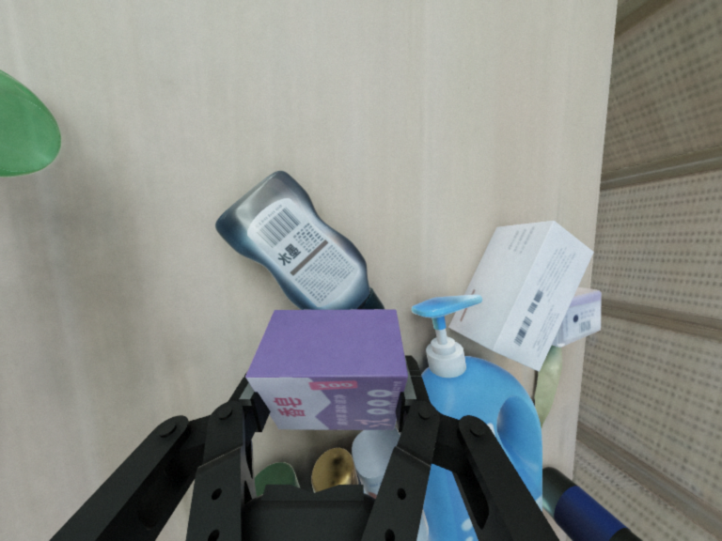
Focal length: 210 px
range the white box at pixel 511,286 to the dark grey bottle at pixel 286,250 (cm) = 19.3
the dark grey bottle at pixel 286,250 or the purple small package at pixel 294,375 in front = purple small package
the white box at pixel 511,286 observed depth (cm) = 18.8
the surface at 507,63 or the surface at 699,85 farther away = surface at 699,85
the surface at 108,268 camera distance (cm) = 14.8
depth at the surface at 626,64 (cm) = 58.5
